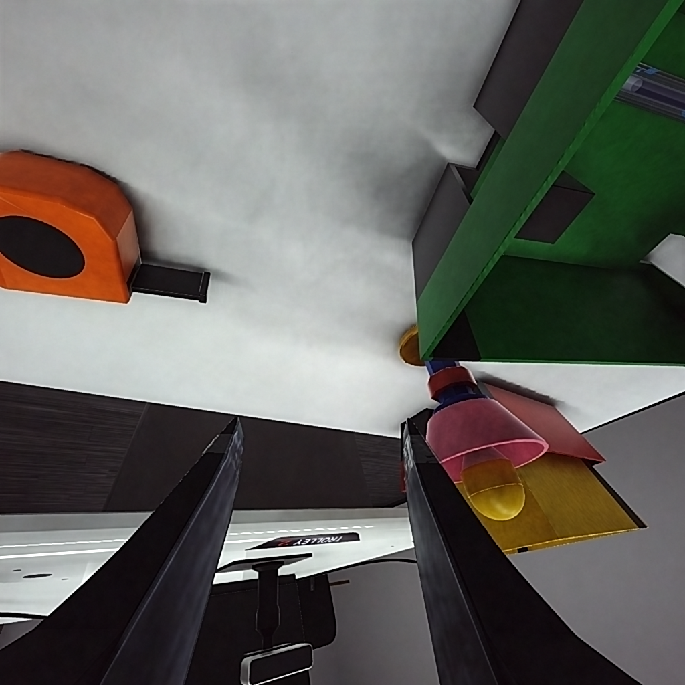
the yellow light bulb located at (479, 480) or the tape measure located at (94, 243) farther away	yellow light bulb
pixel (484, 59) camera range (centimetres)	10.9
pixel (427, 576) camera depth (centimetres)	8.6
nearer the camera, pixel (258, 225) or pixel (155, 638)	pixel (155, 638)
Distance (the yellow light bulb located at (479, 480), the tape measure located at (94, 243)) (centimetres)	19.9
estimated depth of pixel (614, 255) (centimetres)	18.8
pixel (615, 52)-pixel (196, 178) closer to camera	pixel (615, 52)
